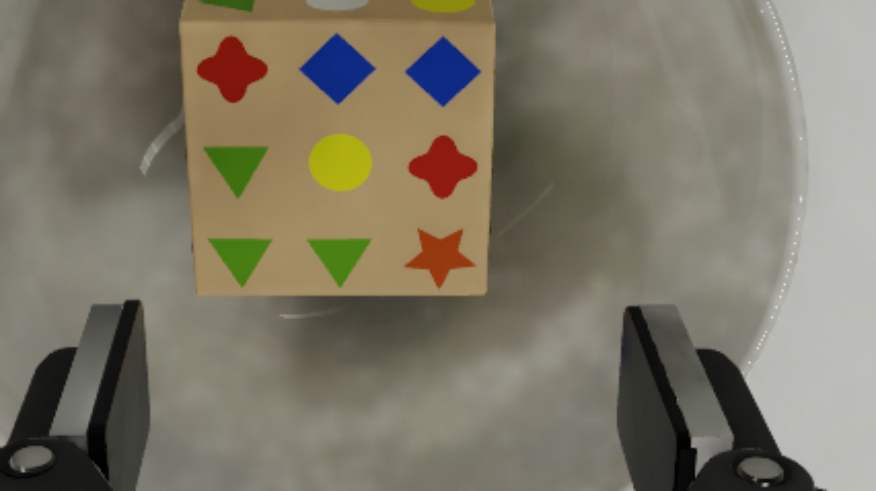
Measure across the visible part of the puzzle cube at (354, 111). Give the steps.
Real size ≈ 5.3 cm
Endpoints: (185, 111), (493, 111)
Size in the image = 493 − 185 = 308 px
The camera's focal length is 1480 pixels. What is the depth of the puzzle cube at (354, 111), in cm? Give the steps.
Depth = focal length × real size / size in the image = 1480 × 5.3 / 308 = 25.5 cm
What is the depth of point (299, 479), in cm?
29.2
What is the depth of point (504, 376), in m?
0.303
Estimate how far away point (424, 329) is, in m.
0.317
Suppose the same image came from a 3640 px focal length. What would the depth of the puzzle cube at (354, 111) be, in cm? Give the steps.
Depth = focal length × real size / size in the image = 3640 × 5.3 / 308 = 62.6 cm
